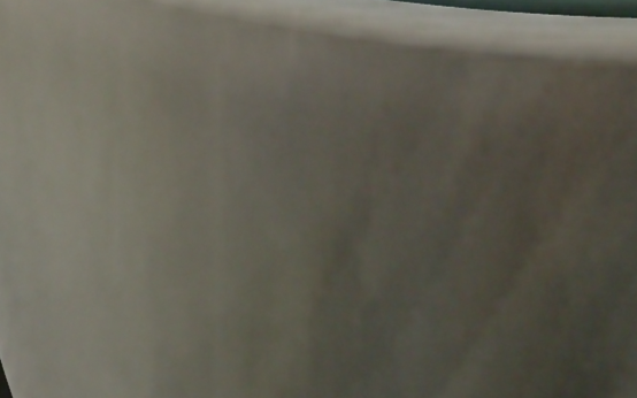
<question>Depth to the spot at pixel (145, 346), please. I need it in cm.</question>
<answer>Approx. 4.9 centimetres</answer>
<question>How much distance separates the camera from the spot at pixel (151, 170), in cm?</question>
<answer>Approx. 4.1 centimetres</answer>
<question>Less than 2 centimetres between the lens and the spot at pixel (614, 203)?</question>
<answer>No</answer>
